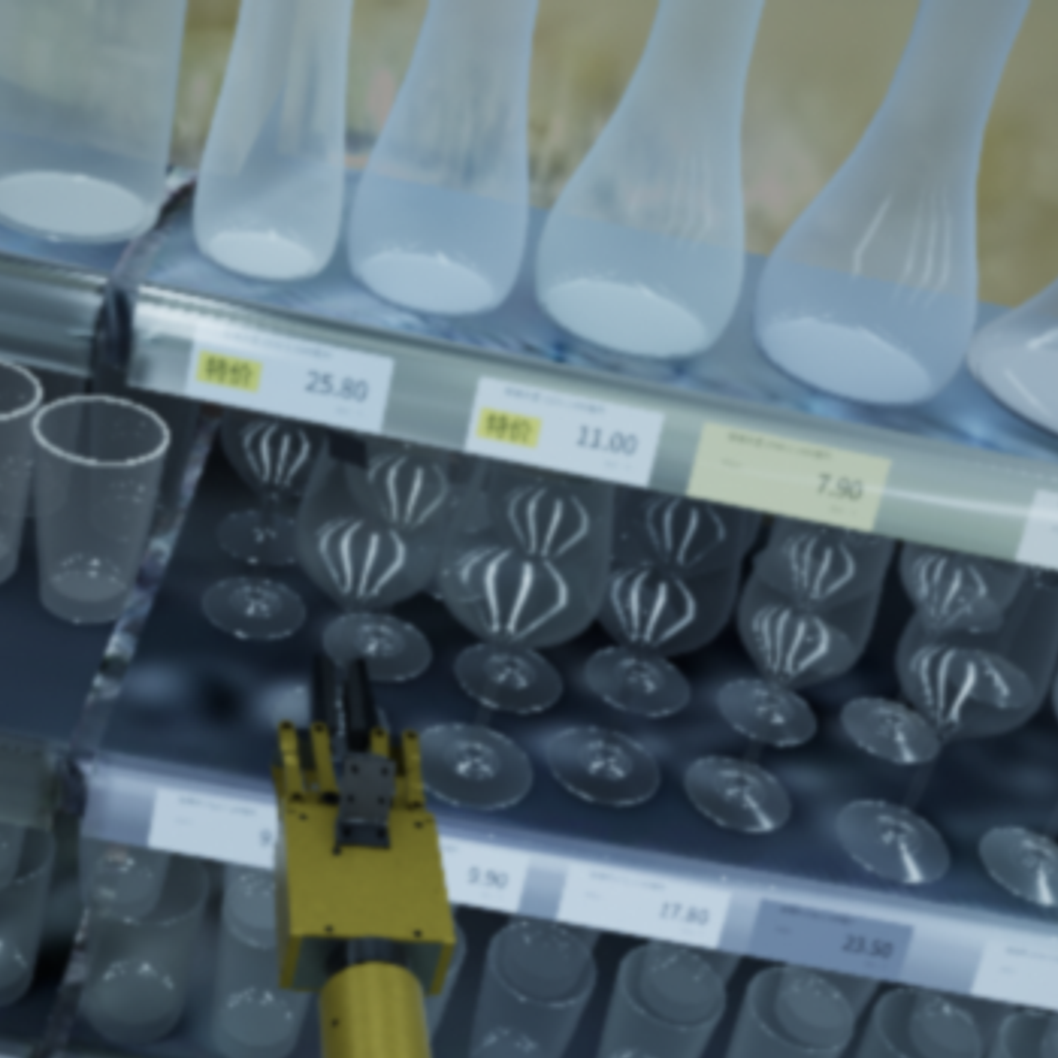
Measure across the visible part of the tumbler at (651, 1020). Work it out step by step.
True size ≈ 6.9 cm
Endpoints: (607, 1010), (709, 1035)
Size in the image = sqrt((709 - 607)^2 + (1035 - 1010)^2) = 105 px
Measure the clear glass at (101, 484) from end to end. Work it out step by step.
True size ≈ 14.3 cm
Endpoints: (101, 396), (101, 621)
Size in the image = 621 - 396 = 225 px
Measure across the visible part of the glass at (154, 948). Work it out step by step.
True size ≈ 7.0 cm
Endpoints: (88, 937), (196, 955)
Size in the image = sqrt((196 - 88)^2 + (955 - 937)^2) = 109 px
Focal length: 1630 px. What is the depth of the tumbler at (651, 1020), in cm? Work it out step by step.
Distance from the camera = focal length * true size / size in the image = 1630 * 6.9 / 105 = 107.1 cm
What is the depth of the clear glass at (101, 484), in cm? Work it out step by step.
Distance from the camera = focal length * true size / size in the image = 1630 * 14.3 / 225 = 103.6 cm
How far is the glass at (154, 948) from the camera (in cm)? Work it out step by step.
Distance from the camera = focal length * true size / size in the image = 1630 * 7.0 / 109 = 104.7 cm
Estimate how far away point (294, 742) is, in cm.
91.2
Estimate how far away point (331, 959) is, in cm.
79.2
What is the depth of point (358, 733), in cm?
94.3
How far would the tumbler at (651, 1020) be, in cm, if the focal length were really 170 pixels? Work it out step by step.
Distance from the camera = focal length * true size / size in the image = 170 * 6.9 / 105 = 11.2 cm
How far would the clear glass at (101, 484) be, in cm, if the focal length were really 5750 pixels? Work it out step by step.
Distance from the camera = focal length * true size / size in the image = 5750 * 14.3 / 225 = 365.4 cm
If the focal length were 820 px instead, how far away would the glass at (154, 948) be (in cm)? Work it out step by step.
Distance from the camera = focal length * true size / size in the image = 820 * 7.0 / 109 = 52.7 cm
